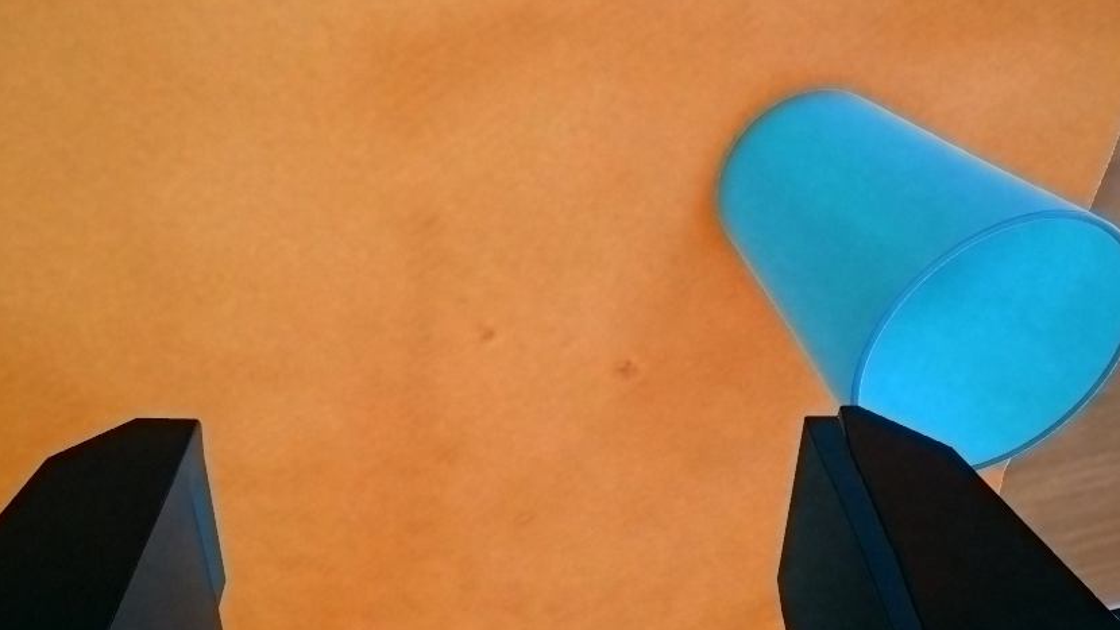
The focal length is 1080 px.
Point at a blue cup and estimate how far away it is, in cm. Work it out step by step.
Position in the image: (970, 320)
Edges: (717, 185), (1104, 380)
Span in the image = sqrt((1104 - 717)**2 + (380 - 185)**2) = 433 px
Actual span ~ 6.1 cm
Depth = focal length * actual span / span in the image = 1080 * 6.1 / 433 = 15.2 cm
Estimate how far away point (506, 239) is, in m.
0.176
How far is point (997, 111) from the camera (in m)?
0.190
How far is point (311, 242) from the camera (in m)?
0.167
